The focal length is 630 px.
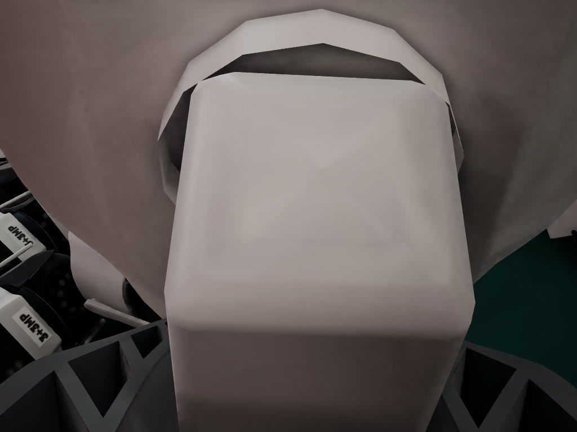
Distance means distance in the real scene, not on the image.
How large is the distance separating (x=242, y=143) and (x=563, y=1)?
0.041 meters

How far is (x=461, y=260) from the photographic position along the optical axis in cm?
6.1

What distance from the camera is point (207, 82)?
0.226 ft

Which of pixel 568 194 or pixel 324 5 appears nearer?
pixel 324 5

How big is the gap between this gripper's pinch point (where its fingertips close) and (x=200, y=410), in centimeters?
5.0

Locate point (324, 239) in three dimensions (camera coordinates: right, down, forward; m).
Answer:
(0.004, 0.002, 0.061)

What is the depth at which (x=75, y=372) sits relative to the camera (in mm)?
86

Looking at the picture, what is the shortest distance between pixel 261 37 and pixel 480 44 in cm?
2.7

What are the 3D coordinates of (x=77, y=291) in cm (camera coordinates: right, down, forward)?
(-20.4, 7.3, 61.1)

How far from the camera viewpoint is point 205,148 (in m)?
0.064

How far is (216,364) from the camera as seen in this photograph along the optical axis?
6.4cm

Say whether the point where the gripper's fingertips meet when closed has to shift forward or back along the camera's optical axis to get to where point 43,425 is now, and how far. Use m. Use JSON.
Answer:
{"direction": "back", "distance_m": 0.041}

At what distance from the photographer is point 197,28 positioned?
0.251 feet

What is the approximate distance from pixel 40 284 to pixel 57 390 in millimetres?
552

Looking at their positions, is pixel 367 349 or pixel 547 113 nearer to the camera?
pixel 367 349

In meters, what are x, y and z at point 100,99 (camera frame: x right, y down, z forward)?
(-0.025, -0.015, 0.084)

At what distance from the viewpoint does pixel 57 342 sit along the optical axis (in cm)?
57.2

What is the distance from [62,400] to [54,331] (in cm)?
53.2

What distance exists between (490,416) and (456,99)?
40 millimetres

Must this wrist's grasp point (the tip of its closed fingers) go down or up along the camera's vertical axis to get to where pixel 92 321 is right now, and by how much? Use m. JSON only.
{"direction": "down", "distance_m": 0.086}

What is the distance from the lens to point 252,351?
0.062m

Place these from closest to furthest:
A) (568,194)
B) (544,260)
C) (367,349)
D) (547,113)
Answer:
(367,349) → (547,113) → (568,194) → (544,260)

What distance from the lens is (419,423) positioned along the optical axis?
0.074 metres

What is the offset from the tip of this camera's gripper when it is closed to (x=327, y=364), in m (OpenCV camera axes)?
(0.003, -0.005, -0.057)

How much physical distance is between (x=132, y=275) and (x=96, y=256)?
1.571 ft

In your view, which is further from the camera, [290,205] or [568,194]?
[568,194]

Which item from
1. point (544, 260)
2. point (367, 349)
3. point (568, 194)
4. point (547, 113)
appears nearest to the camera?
point (367, 349)
